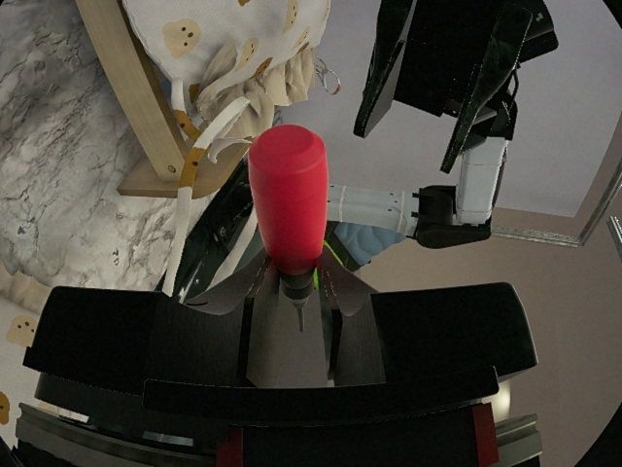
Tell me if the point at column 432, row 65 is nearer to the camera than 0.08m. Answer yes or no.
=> no
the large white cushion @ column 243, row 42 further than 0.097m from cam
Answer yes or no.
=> yes
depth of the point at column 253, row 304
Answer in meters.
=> 0.081m
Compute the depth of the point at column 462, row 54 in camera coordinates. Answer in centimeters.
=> 16.7cm
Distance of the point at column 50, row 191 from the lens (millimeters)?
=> 234mm
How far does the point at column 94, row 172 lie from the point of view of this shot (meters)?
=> 0.289m
